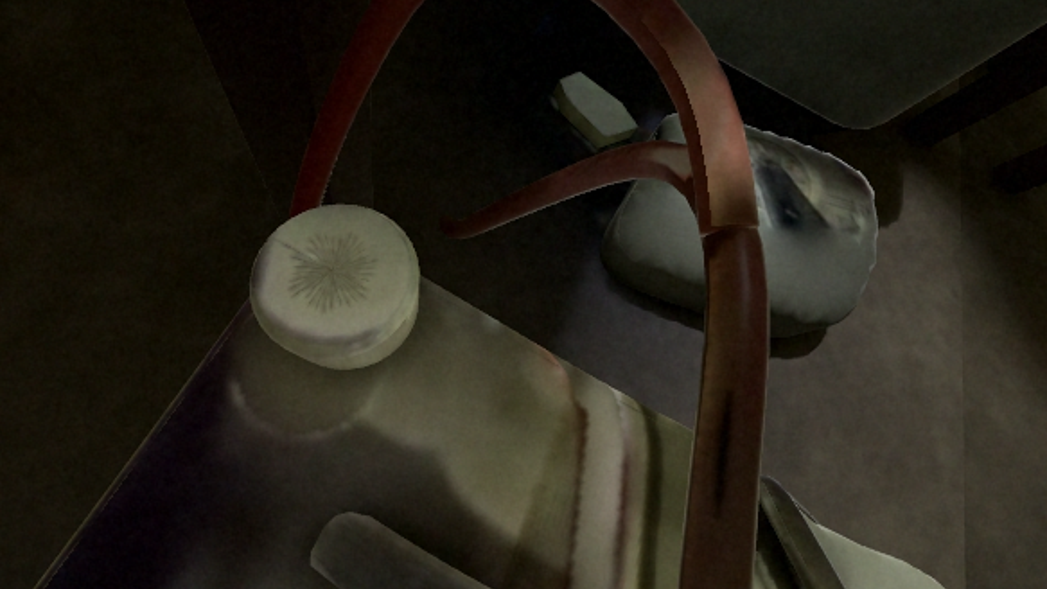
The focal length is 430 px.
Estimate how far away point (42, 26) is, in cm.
40.8
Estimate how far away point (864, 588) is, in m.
0.151
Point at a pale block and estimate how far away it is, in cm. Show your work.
Location: (580, 92)
Edges: (562, 79), (623, 139)
Size in pixels = sqrt((623 - 562)^2 + (139 - 79)^2) = 86 px
Actual size ≈ 9.8 cm
Distance from the camera = focal length * actual size / size in pixels = 430 * 9.8 / 86 = 49.0 cm
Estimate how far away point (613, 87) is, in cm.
53.5
